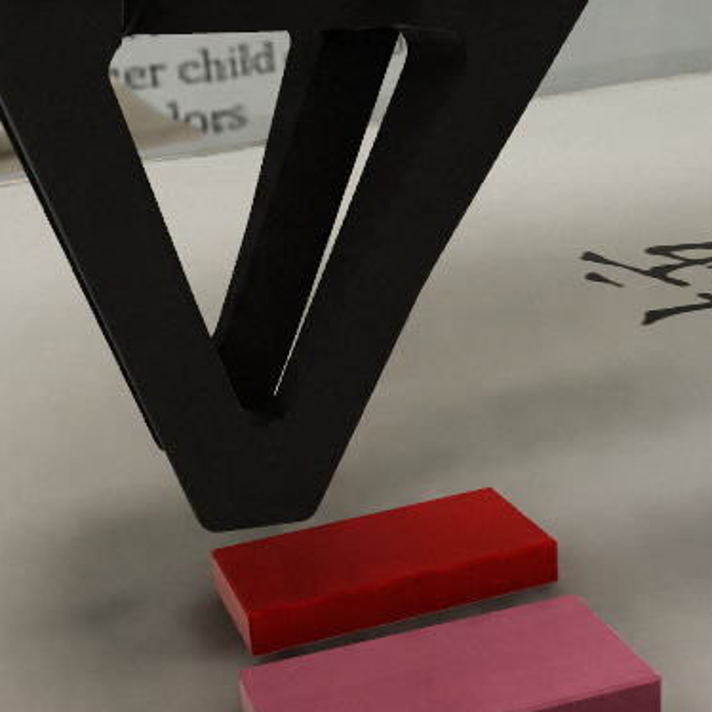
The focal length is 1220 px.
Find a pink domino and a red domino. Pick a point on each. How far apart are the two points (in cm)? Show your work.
Pink domino: at (503, 686), depth: about 13.8 cm
Red domino: at (377, 572), depth: about 16.5 cm
Difference across the image: about 1.4 cm
Depth difference = 16.5 - 13.8 = 2.7 cm
Total distance = sqrt(difference across the image^2 + depth difference^2) = sqrt(1.4^2 + 2.7^2) = 3.0 cm
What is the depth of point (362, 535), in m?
0.17
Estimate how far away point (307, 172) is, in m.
0.17
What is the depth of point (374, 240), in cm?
13.4
